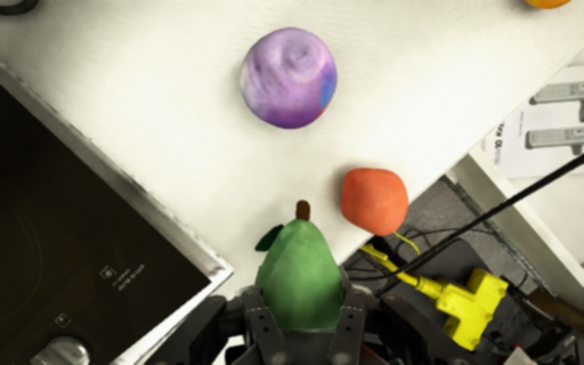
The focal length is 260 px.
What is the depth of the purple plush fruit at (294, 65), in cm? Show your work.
Real size: about 6.0 cm
Edges: (266, 121), (311, 32)
Size in pixels = sqrt((311 - 266)^2 + (121 - 32)^2) = 100 px
Depth = focal length * real size / size in pixels = 260 * 6.0 / 100 = 15.6 cm
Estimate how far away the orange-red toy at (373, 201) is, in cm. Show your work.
Real size: about 4.8 cm
Edges: (341, 199), (408, 204)
Size in pixels = sqrt((408 - 341)^2 + (204 - 199)^2) = 67 px
Depth = focal length * real size / size in pixels = 260 * 4.8 / 67 = 18.6 cm
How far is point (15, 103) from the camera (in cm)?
21.4
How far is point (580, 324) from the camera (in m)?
0.371
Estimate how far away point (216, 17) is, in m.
0.208
